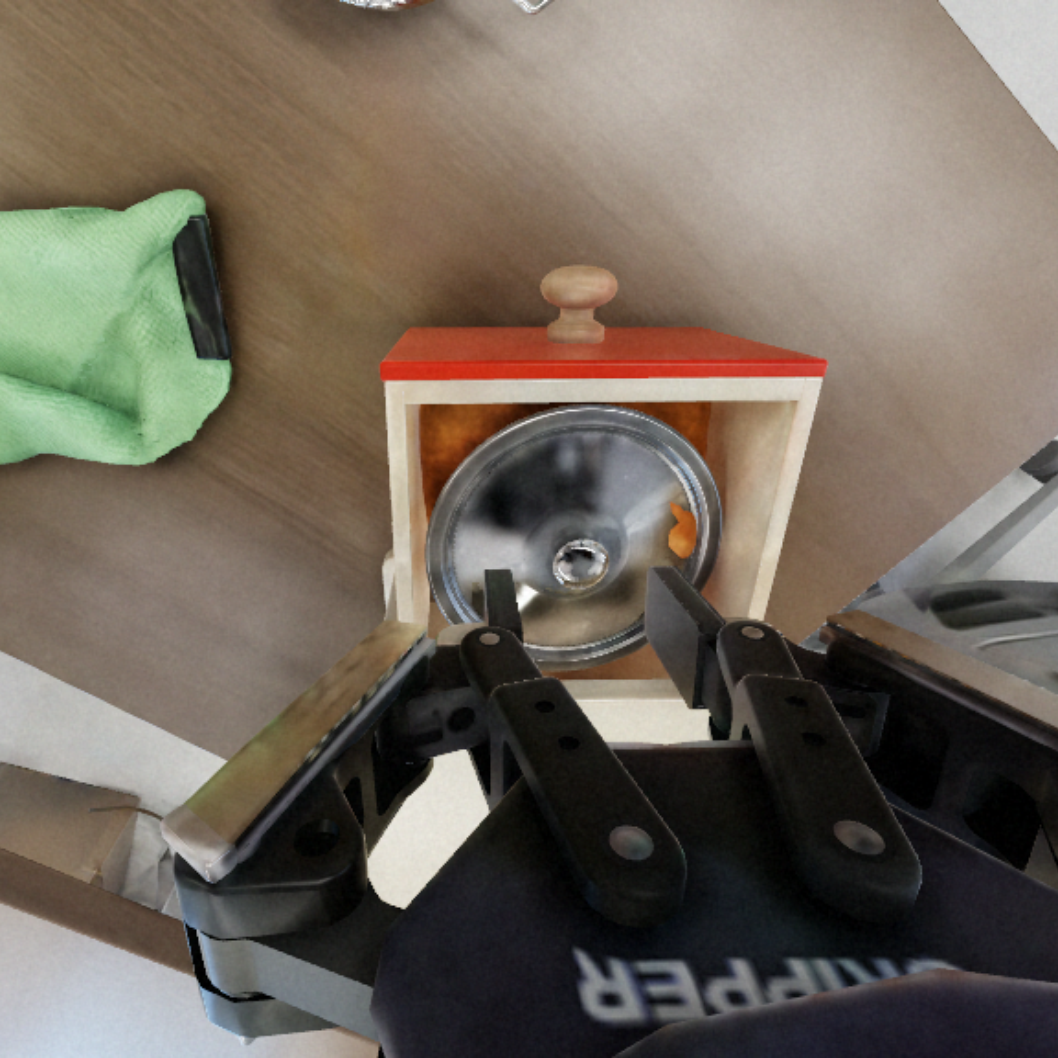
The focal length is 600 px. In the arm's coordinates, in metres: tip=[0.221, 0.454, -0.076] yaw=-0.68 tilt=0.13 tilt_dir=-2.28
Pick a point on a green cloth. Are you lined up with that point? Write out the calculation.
Green cloth: at (11, 382)
Going straight down, the gripper lands at: (564, 557)
Error right in the picture ≈ -0.211 m
Error up in the picture ≈ 0.044 m
Picture right, in the arm's axes = (cos(yaw), sin(yaw)) = (cos(-0.68), sin(-0.68)) = (0.778, -0.629)
Picture up, in the arm's axes = (-sin(yaw), cos(yaw)) = (0.629, 0.778)
Move = error right * picture right + error up * picture up = -0.211 * (0.778, -0.629) + 0.044 * (0.629, 0.778) = (-0.136, 0.167) m
New position = tip + move = (0.221, 0.454) + (-0.136, 0.167) = (0.085, 0.621) m
Length of the move = sqrt((-0.136)^2 + 0.167^2) = 0.215 m
Lined up (within 0.02 m)? 0.215 >= 0.02, so no
